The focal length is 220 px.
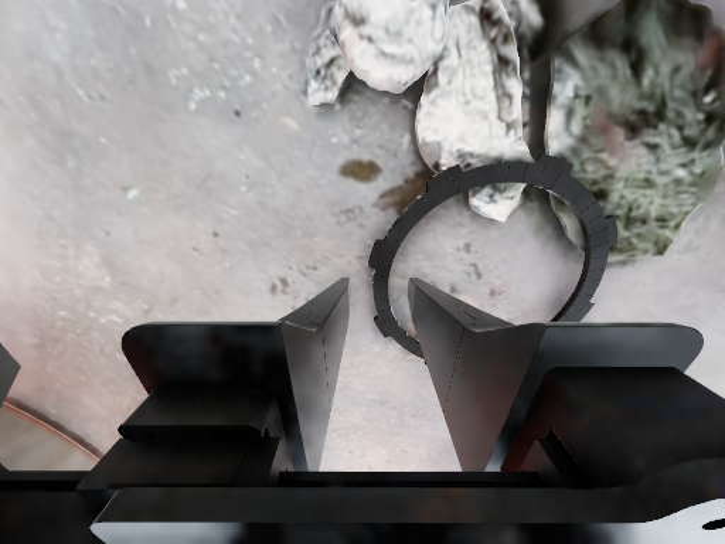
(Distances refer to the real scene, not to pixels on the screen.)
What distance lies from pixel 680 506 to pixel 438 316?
0.175ft

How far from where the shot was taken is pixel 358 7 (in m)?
0.074

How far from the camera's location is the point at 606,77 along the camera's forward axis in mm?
84

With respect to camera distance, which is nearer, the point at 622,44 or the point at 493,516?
the point at 493,516

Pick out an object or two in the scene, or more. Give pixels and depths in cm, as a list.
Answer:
- black clutch plate (574, 190): 9.5 cm
- white rag (479, 106): 8.7 cm

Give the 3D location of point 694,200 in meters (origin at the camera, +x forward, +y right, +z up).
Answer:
(0.100, 0.149, 0.032)

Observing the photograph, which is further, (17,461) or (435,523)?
(17,461)

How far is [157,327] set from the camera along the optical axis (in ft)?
0.121

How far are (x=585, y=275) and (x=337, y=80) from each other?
0.484 feet

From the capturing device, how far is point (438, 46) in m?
0.078

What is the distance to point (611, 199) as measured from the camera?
0.099 meters

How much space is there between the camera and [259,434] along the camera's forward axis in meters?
0.038

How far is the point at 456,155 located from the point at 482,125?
0.043 ft

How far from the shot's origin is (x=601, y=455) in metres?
0.031

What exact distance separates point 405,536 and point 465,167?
112 millimetres

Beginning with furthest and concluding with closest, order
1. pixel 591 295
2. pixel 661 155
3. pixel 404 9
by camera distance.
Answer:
pixel 591 295
pixel 661 155
pixel 404 9

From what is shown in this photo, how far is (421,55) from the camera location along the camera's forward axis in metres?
0.078

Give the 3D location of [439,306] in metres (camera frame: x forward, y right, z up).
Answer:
(0.074, 0.026, -0.012)
